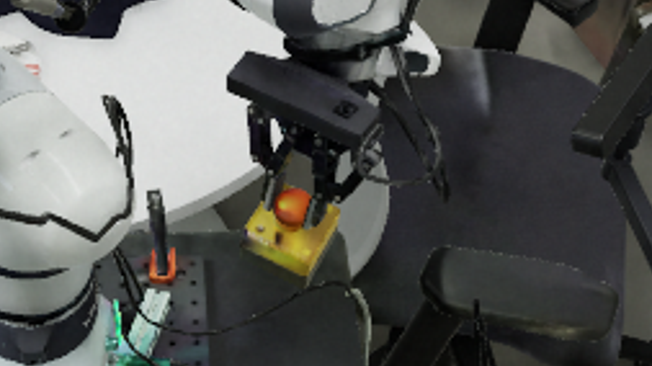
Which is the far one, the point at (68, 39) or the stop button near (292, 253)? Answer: The point at (68, 39)
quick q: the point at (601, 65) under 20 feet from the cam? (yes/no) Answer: Yes
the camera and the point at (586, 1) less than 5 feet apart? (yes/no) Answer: No
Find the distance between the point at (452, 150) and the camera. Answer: 7.5 feet
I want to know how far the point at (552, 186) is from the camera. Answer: 7.4 feet
